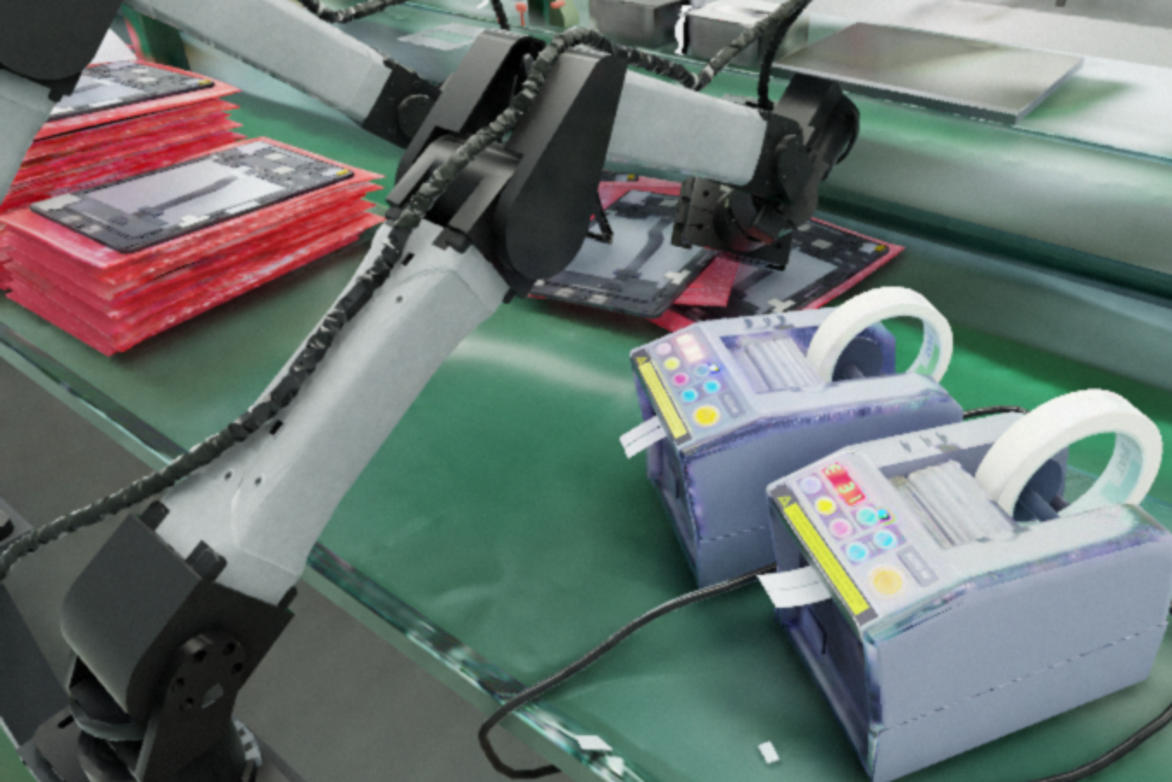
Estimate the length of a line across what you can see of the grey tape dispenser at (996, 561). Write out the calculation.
Actual size ≈ 20.8 cm
Edge pixels: (792, 644), (1138, 505)
Size in the image = √((1138 − 792)² + (644 − 505)²) = 373 px
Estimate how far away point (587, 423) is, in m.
0.74
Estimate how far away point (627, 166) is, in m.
1.21
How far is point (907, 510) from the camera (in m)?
0.46
